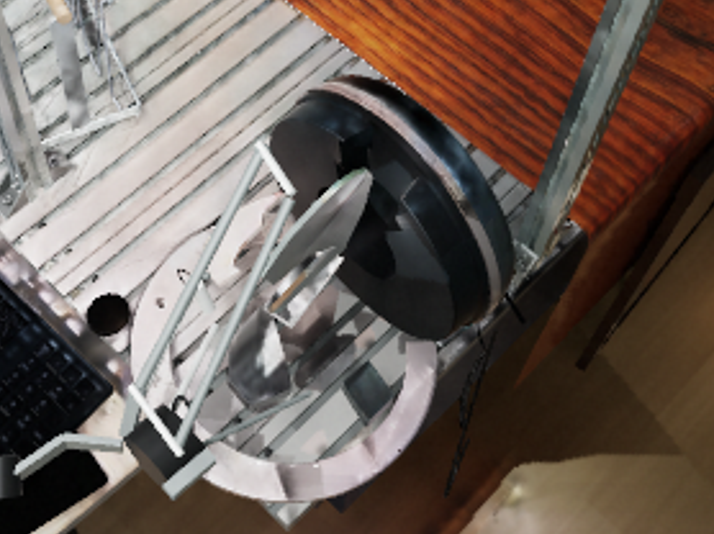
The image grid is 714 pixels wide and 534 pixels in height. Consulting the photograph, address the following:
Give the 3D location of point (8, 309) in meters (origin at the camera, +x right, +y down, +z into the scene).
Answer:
(-0.330, 0.040, 1.196)

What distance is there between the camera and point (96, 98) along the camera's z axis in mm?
1309

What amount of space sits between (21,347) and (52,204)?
15.5 cm

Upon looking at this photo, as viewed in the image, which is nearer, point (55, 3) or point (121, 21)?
point (55, 3)

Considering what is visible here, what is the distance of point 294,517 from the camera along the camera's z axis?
3.739 ft

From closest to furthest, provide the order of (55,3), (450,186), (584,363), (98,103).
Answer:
(450,186)
(55,3)
(98,103)
(584,363)

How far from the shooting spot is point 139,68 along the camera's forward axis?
4.361ft

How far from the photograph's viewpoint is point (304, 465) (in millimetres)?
1151

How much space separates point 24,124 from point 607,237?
0.617 meters

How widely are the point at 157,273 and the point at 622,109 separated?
1.705 feet

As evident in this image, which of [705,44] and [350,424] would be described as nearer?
[350,424]

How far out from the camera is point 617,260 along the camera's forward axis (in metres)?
1.598

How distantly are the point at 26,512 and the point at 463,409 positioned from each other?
43.1 centimetres

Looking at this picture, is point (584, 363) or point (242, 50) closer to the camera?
point (242, 50)

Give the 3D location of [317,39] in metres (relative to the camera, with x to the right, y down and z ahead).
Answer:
(-0.043, -0.247, 1.362)

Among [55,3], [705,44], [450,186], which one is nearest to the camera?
[450,186]

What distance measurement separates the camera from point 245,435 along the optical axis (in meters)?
1.167

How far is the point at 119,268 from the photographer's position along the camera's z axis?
1228 mm

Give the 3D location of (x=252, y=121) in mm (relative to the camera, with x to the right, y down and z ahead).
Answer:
(-108, -151, 1312)

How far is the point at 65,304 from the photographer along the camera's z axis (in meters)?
1.222

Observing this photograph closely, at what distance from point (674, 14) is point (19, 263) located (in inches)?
29.90

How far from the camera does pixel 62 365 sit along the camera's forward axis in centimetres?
117.7

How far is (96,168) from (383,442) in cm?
40.0
